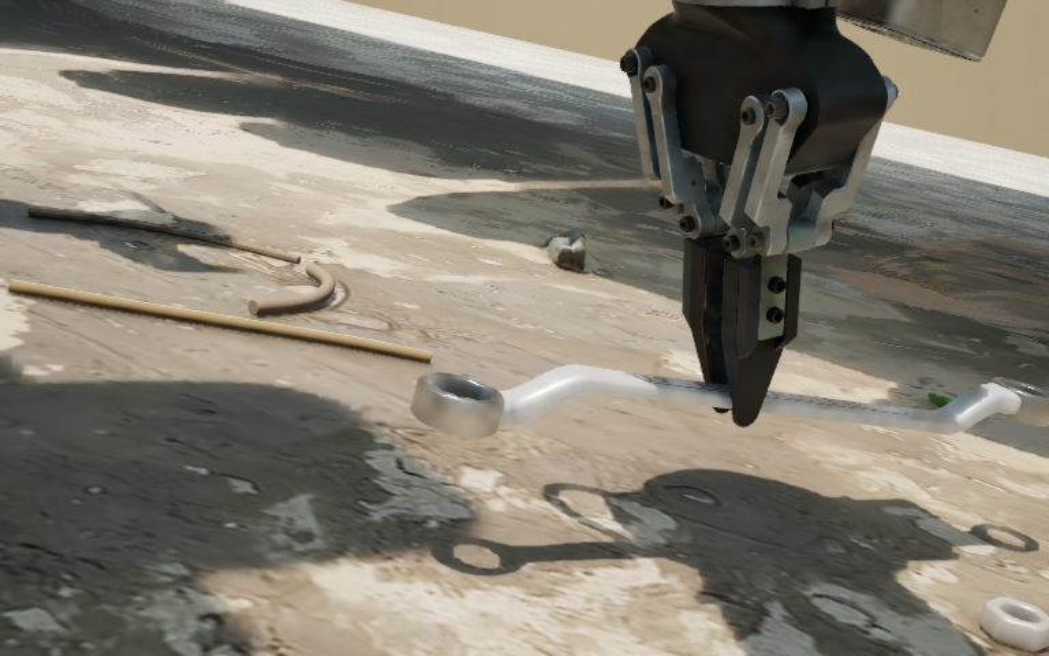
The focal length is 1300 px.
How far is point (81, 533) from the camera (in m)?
0.368
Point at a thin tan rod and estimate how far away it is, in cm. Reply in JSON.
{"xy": [93, 299], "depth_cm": 58.2}
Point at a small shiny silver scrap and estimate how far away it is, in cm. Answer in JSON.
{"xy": [571, 241], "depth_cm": 92.6}
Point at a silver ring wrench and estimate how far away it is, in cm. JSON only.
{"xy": [476, 398], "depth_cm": 39.1}
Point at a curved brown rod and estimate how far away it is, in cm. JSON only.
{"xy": [295, 258], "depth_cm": 74.7}
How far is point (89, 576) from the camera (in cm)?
34.5
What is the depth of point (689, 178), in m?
0.411
